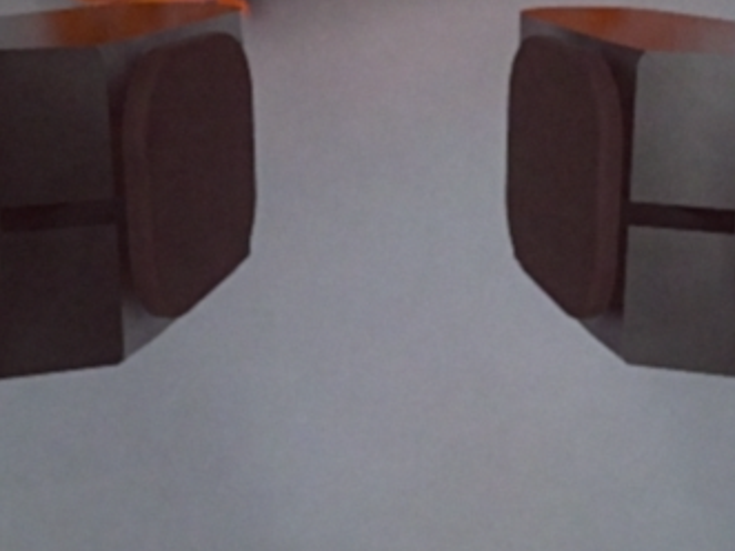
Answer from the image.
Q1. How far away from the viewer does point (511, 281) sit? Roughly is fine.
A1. About 15 in

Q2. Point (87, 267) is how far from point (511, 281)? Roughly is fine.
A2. About 11 in

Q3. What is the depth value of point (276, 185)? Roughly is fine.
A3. About 15 in

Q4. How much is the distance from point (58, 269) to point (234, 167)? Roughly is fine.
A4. About 1 in

